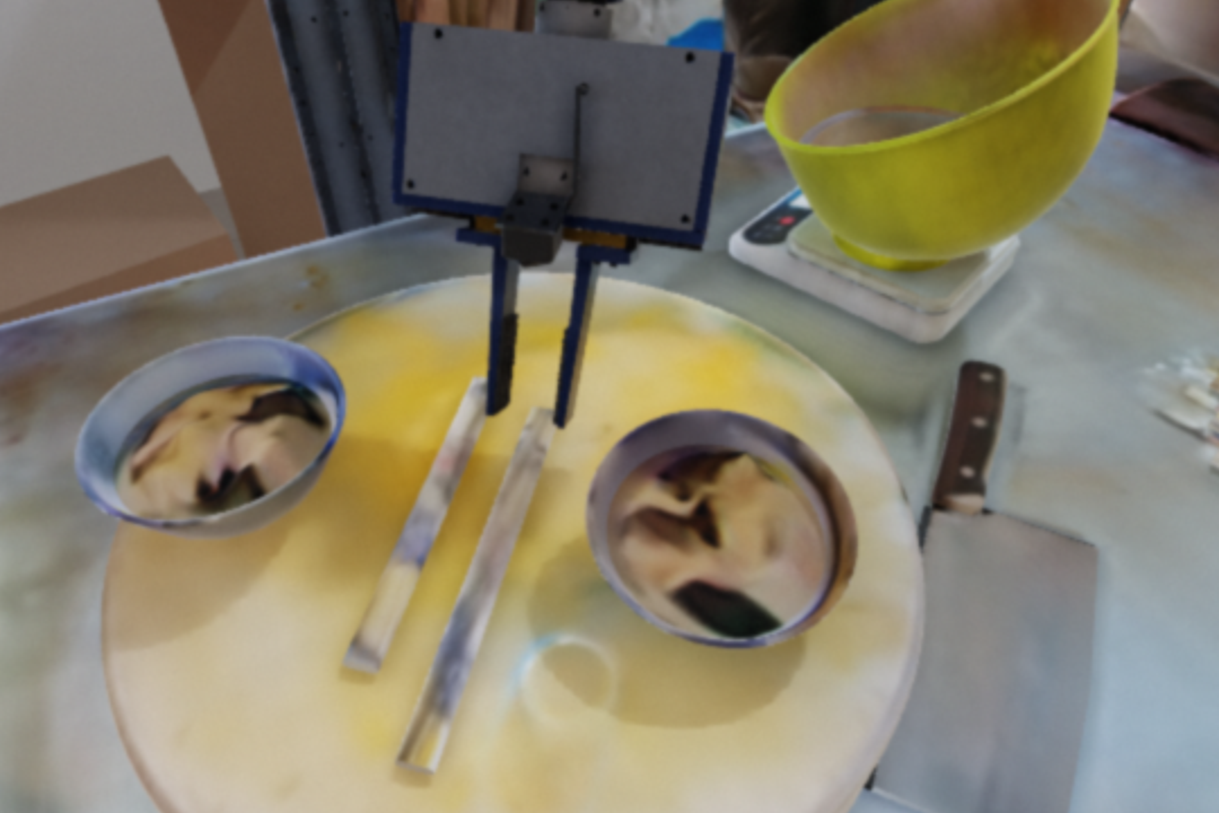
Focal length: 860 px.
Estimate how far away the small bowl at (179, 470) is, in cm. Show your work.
True span ≈ 13.2 cm
Opposite edges: (79, 438), (338, 438)
Span in pixels = 338 - 79 = 259 px
Distance = focal length * true span / span in pixels = 860 * 13.2 / 259 = 43.8 cm
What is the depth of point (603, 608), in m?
0.413
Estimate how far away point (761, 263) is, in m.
0.677
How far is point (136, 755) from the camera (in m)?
0.371
